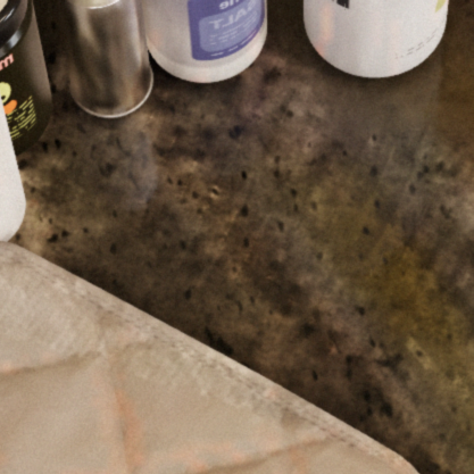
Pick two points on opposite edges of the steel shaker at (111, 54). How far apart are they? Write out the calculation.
Physical span: about 2.9 cm
Opposite edges: (67, 61), (147, 49)
Span in pixels = sqrt((147 - 67)^2 + (61 - 49)^2) = 81 px
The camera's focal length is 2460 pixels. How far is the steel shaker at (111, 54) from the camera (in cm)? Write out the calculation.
Depth = focal length * physical span / span in pixels = 2460 * 2.9 / 81 = 88.1 cm
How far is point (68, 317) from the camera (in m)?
0.849
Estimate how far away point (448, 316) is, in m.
0.845
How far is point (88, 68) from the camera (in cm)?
85.6
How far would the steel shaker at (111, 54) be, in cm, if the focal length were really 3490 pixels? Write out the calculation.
Depth = focal length * physical span / span in pixels = 3490 * 2.9 / 81 = 125.0 cm
